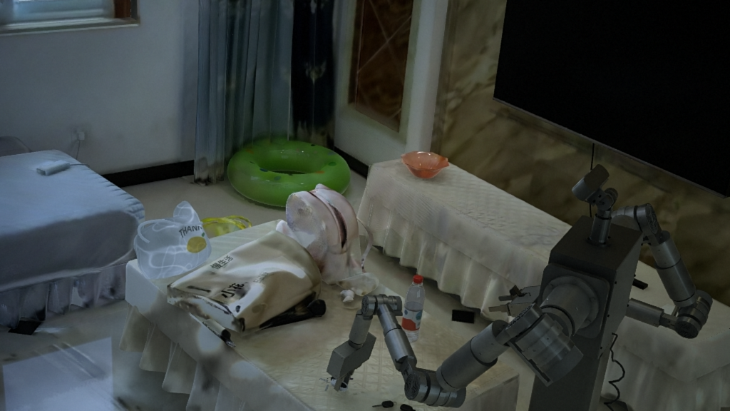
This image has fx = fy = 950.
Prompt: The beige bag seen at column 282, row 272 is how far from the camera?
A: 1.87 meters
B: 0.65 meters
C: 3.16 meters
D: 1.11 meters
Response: C: 3.16 meters

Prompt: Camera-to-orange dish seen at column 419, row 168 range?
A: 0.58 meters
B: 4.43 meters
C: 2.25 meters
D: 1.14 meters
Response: B: 4.43 meters

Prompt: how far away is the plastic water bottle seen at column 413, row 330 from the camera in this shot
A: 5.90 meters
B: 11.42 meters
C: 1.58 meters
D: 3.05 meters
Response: D: 3.05 meters

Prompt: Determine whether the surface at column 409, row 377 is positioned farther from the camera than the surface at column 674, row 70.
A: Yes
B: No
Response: B: No

